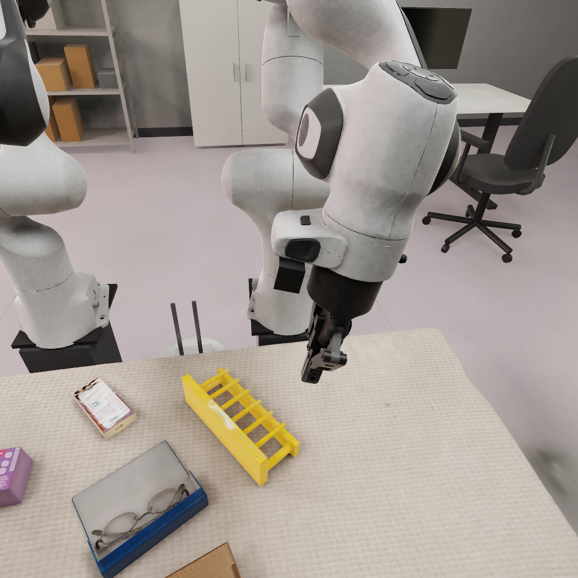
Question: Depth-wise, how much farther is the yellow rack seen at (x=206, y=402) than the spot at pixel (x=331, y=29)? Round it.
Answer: About 0.18 m.

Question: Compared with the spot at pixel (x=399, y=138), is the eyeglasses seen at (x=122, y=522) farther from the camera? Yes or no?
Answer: Yes.

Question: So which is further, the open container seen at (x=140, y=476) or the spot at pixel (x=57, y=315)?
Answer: The spot at pixel (x=57, y=315).

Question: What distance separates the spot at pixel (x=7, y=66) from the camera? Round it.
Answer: About 0.40 m.

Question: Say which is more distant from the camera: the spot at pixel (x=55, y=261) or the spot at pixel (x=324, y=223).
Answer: The spot at pixel (x=55, y=261).

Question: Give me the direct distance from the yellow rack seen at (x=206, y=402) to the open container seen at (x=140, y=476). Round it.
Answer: About 0.15 m.

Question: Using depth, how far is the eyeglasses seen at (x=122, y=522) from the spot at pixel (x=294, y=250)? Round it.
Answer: About 0.48 m.

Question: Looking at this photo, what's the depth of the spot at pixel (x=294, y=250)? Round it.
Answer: About 0.38 m.

